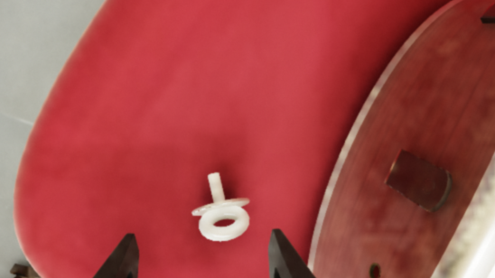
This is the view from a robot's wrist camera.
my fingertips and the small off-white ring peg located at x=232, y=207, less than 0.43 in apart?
no
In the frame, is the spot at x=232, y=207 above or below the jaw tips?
above
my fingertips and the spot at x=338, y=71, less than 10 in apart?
yes
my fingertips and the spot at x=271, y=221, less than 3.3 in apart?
yes
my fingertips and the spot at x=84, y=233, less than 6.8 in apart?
yes
